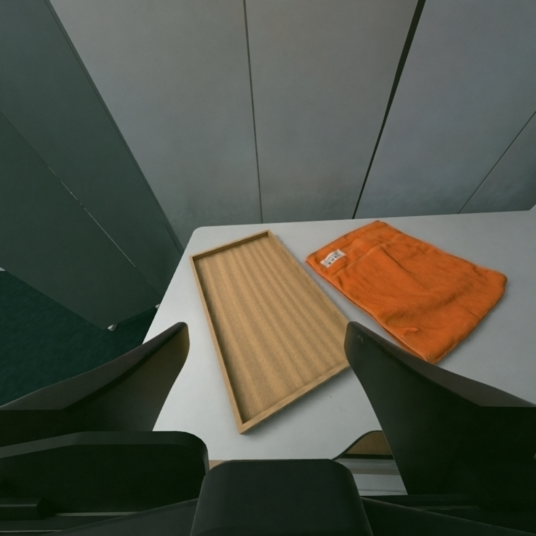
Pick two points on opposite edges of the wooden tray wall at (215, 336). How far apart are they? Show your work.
True size ≈ 41.1 cm
Endpoints: (193, 259), (242, 432)
Apparent size = sqrt((242 - 193)^2 + (432 - 259)^2) = 180 px
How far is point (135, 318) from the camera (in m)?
1.296
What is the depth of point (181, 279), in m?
0.518
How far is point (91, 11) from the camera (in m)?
0.398
